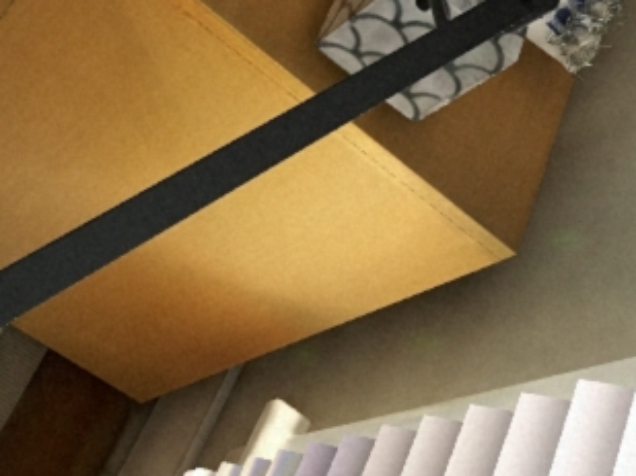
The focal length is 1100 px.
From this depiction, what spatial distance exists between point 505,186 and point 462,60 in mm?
187

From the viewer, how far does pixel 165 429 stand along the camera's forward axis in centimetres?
149.1

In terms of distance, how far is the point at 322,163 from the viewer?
38.29 inches

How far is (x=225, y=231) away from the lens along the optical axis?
1119mm

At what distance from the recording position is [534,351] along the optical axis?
0.938 meters

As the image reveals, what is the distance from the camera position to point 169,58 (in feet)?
3.042

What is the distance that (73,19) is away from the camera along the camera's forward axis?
929 millimetres

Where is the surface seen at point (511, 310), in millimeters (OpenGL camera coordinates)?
(178, -67, -1010)

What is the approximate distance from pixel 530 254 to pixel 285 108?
288 mm

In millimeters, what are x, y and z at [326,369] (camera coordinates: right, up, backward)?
(9, -150, -1245)

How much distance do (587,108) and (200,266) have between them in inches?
17.45

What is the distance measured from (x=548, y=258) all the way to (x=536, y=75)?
7.14 inches

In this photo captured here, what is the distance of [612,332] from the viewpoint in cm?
86.8

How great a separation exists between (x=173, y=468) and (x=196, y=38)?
66.6cm

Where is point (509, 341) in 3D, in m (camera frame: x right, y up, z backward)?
(0.171, -0.092, -0.980)

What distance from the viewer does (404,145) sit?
3.088ft

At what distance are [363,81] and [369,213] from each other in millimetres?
507

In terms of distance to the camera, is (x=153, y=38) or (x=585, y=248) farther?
(x=585, y=248)

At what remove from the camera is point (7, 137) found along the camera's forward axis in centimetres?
111.3
